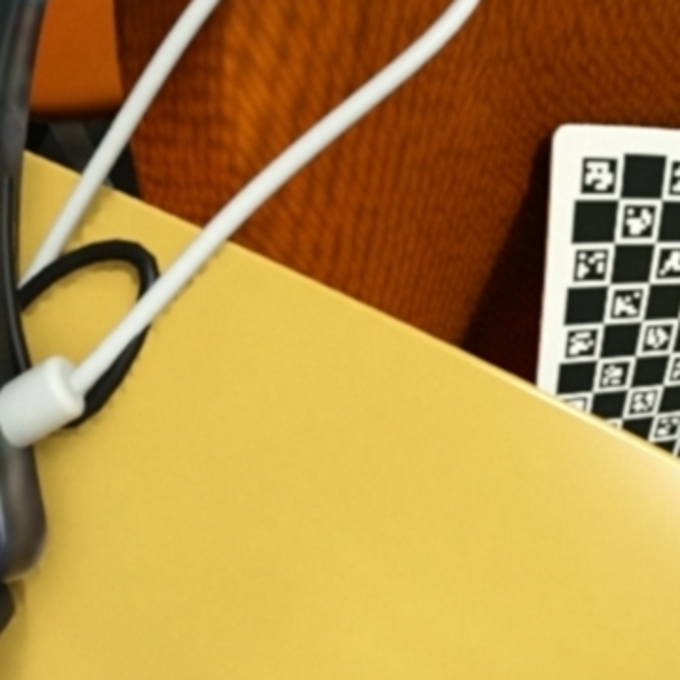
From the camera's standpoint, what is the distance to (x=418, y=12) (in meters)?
0.13

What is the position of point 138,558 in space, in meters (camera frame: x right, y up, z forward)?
(-0.035, -0.035, 0.083)

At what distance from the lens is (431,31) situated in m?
0.09

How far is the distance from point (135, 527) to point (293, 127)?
93 millimetres

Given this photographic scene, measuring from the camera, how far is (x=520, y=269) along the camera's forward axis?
0.25 metres

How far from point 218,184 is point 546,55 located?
12.6 cm

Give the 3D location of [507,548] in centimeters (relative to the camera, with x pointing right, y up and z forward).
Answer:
(2.5, -3.2, 7.7)

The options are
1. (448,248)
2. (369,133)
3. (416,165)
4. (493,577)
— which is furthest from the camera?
(448,248)

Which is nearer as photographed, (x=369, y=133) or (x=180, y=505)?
(x=180, y=505)

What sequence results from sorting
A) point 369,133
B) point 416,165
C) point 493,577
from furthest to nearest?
point 416,165 > point 369,133 > point 493,577

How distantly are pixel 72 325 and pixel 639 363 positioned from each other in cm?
24.3

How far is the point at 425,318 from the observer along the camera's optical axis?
0.799 ft

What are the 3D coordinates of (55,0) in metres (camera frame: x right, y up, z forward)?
(-0.359, 0.405, 0.526)

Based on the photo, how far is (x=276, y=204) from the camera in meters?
0.13

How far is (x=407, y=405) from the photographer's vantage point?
84 mm

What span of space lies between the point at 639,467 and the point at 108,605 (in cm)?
9.2

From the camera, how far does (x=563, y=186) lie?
0.20 m

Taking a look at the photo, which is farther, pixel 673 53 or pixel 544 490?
pixel 673 53

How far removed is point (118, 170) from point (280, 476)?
104.5 centimetres

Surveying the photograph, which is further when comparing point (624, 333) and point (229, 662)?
point (624, 333)

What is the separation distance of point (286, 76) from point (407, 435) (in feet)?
0.27

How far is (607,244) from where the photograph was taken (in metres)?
0.21

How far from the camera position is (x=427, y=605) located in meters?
0.08
